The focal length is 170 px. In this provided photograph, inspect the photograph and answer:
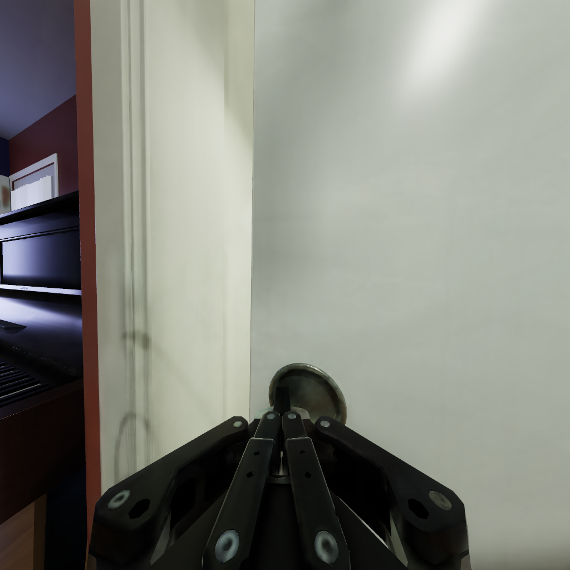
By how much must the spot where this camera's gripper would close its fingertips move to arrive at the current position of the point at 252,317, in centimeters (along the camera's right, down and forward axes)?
(-2.6, -6.9, 0.4)

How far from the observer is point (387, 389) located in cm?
11.2

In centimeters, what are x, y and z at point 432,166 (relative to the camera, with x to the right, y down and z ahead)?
(8.9, -7.2, 10.0)

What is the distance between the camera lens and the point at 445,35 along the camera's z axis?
0.097 metres

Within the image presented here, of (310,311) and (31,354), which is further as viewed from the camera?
(31,354)

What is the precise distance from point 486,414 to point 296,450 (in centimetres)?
11.3

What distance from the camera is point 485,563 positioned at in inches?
3.82

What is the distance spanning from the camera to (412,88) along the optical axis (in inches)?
4.04

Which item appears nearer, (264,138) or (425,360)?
(425,360)

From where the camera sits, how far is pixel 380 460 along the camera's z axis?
0.071 m

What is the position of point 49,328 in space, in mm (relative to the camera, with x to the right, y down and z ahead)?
(-713, 133, 503)

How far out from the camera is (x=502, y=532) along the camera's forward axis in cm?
9.4

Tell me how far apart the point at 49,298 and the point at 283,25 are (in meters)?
1.024

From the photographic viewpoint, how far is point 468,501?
0.324ft

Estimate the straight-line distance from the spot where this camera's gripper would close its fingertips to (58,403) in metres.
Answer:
0.442

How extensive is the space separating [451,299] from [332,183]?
0.107 meters

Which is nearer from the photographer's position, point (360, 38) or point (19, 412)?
point (360, 38)

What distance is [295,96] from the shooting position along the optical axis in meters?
0.127

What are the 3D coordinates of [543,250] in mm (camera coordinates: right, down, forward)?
(134, -18, 86)

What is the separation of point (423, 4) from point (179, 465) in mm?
276

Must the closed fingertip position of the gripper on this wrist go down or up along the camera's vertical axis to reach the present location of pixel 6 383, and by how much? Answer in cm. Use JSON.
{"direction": "down", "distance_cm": 14.7}

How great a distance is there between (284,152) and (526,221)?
0.153m

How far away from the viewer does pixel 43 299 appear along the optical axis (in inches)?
24.83

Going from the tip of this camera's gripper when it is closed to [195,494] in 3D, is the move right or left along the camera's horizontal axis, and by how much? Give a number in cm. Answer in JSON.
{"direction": "left", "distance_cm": 3.7}

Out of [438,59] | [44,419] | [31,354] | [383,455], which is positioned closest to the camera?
[383,455]

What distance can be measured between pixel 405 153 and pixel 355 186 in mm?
32

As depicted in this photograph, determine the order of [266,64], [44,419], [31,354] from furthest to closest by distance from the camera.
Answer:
[31,354] > [44,419] > [266,64]
